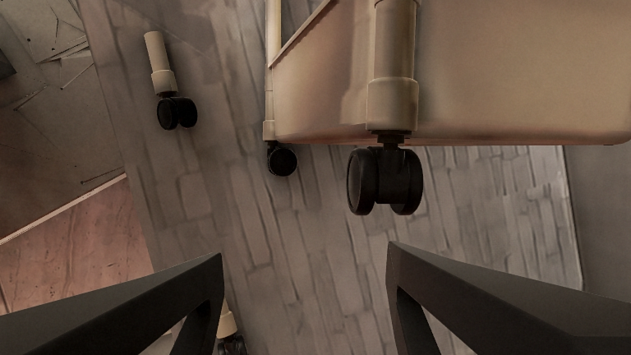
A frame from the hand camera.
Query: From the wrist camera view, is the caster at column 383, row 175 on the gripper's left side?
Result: No
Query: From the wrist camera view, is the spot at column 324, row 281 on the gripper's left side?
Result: No
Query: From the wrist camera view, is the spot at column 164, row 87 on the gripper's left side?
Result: Yes
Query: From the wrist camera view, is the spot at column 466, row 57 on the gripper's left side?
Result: No
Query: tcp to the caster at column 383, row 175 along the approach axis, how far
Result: 4.5 cm in the pointing direction.
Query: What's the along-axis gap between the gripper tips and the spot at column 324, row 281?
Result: About 26.7 cm along the axis.
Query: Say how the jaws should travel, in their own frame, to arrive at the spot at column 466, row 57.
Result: It's 6.7 cm to the right, 5.7 cm up and 7.3 cm forward in the gripper's frame.
